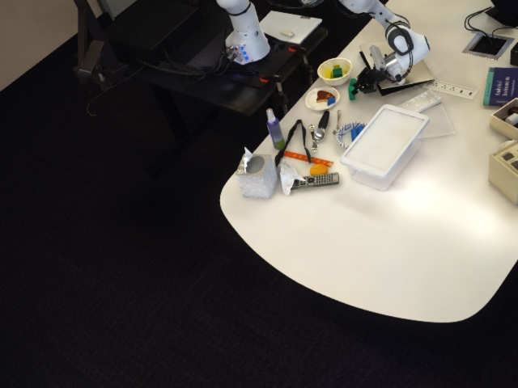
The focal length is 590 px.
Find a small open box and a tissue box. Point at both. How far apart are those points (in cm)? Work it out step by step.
Small open box: at (509, 132), depth ≈ 213.7 cm
Tissue box: at (254, 168), depth ≈ 219.5 cm
Offset across the image ≈ 93.9 cm
Depth offset = 219.5 - 213.7 = 5.8 cm
Total distance = sqrt(offset across the image^2 + depth offset^2) = sqrt(93.9^2 + 5.8^2) = 94.1 cm
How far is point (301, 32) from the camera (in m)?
2.646
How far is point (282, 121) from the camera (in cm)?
252.8
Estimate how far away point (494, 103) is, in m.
2.265
